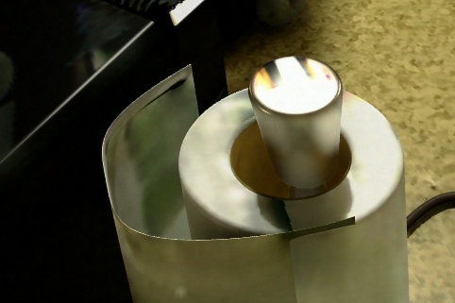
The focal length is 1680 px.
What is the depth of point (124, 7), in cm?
69.0
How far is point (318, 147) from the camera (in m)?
0.600
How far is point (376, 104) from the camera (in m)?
1.083
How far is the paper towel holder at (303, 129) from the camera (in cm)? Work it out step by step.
Physical size ~ 4.8 cm
Edge pixels: (284, 56), (325, 182)
Size in pixels = sqrt((325 - 284)**2 + (182 - 56)**2) = 133 px
Distance from the camera = focal length * physical size / size in pixels = 1680 * 4.8 / 133 = 60.6 cm
